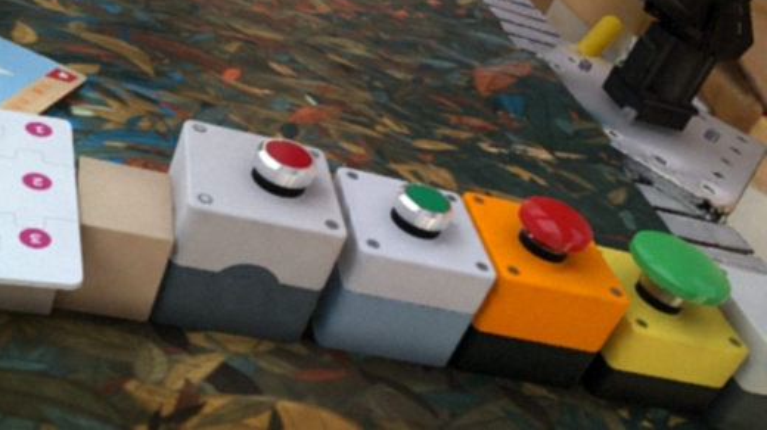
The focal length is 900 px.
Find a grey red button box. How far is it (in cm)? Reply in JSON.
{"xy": [264, 203], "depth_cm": 40.4}
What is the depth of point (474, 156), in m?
0.685
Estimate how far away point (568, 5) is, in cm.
165.5
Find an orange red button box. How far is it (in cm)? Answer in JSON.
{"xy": [570, 311], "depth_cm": 44.7}
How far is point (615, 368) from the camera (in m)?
0.472
